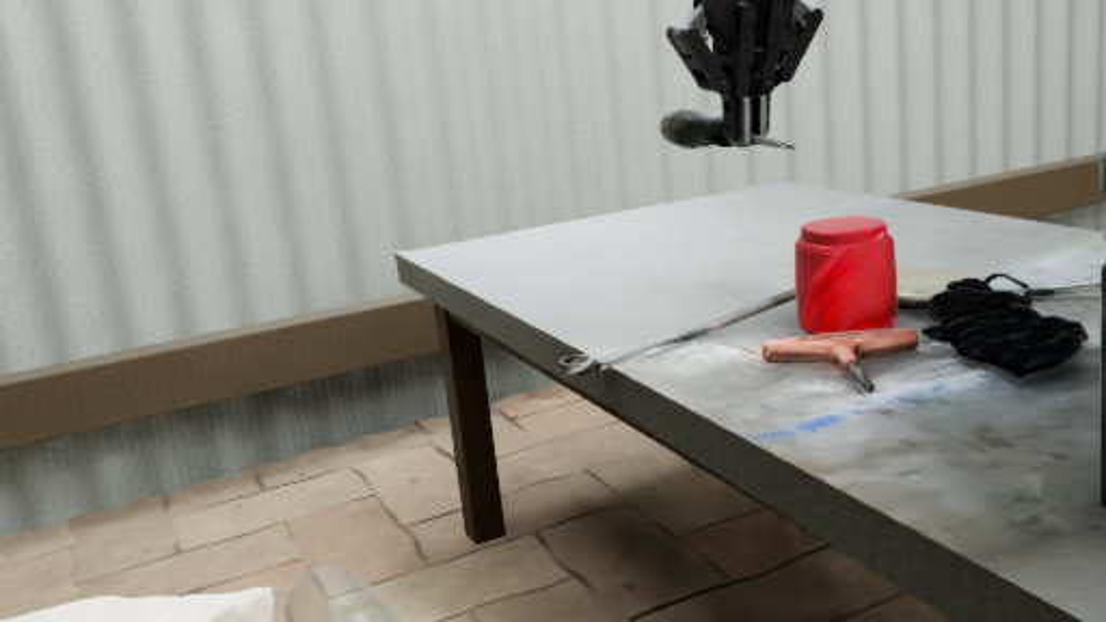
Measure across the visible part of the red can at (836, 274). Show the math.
Actual span ≈ 6.5 cm
Endpoints: (795, 276), (895, 272)
Apparent span = √((895 − 795)² + (276 − 272)²) = 100 px
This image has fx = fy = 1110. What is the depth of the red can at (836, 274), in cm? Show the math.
Distance from the camera = focal length × actual span ÷ apparent span = 1110 × 6.5 ÷ 100 = 72.2 cm
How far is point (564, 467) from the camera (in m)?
1.370
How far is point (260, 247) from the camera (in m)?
1.448
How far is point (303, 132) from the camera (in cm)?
144.5
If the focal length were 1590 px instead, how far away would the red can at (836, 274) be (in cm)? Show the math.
Distance from the camera = focal length × actual span ÷ apparent span = 1590 × 6.5 ÷ 100 = 103.3 cm
